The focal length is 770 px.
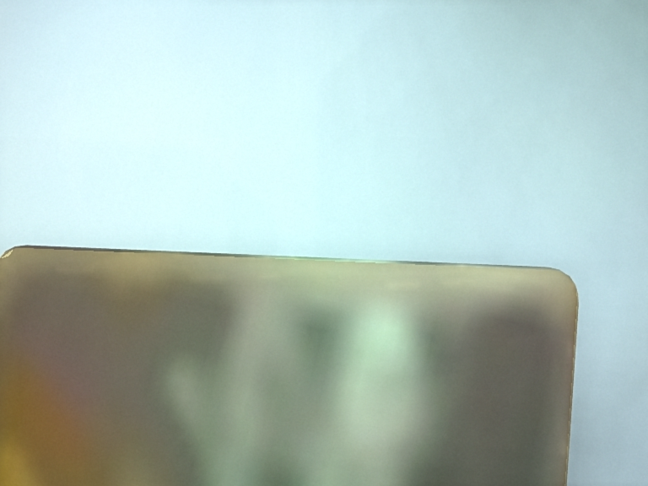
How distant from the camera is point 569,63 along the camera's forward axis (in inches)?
5.84

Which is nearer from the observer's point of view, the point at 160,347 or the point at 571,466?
the point at 160,347

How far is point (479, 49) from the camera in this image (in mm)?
148

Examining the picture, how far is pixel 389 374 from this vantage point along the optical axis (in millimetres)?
81

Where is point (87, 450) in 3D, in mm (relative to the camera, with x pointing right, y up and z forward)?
(-25, -22, 80)

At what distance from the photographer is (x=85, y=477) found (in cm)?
8.0

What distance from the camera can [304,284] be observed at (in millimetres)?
81

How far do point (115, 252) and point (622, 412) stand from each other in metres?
0.104

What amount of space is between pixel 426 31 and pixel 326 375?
3.53 inches

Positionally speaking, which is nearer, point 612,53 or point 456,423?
point 456,423

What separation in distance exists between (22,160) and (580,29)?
110 millimetres

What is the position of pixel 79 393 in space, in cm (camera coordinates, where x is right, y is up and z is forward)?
(-2.5, -1.6, 8.0)

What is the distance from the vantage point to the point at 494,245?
146mm

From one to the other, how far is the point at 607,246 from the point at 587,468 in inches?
1.64

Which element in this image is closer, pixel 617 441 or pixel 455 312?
pixel 455 312

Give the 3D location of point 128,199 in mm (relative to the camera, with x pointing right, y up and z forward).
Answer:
(-37, 8, 147)

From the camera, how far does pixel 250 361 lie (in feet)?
0.264

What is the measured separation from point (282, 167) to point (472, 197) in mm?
37

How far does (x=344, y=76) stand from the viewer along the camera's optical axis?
0.148 metres

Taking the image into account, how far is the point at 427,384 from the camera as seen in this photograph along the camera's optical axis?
3.17 inches
